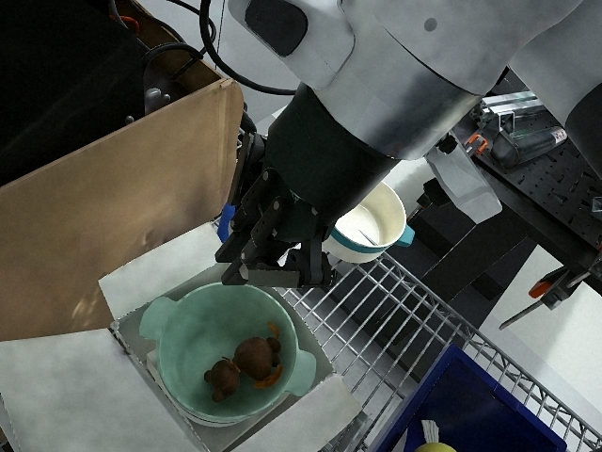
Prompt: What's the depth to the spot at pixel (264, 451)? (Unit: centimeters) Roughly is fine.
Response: Around 33cm.

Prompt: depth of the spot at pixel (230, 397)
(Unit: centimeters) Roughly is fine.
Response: I'd say 40cm.

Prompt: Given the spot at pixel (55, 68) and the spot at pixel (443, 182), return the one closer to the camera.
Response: The closer one is the spot at pixel (443, 182).

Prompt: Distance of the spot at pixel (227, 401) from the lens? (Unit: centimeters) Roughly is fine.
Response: Its depth is about 40cm.

